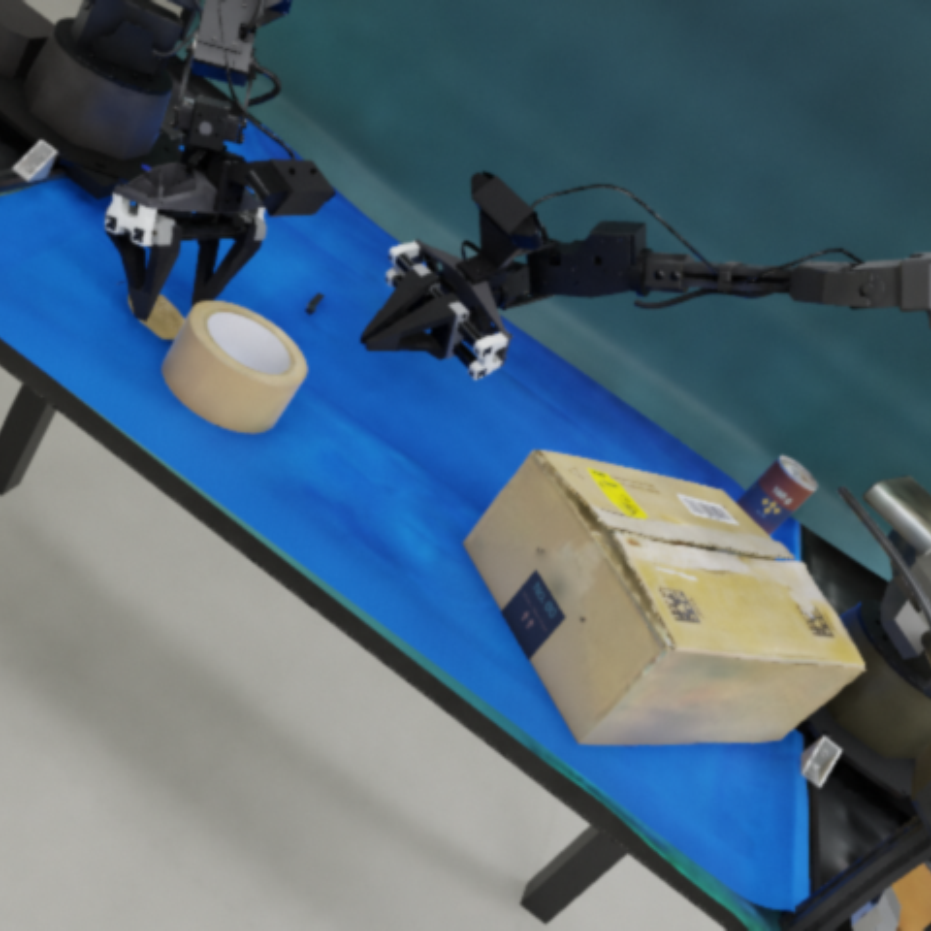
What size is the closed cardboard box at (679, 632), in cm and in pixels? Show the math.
Real span ≈ 27.9 cm
Opposite edges: (573, 455), (745, 742)
Span in the image = sqrt((745 - 573)^2 + (742 - 455)^2) = 335 px
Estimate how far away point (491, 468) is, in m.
1.120
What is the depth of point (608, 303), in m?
1.412
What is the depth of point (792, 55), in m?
1.259
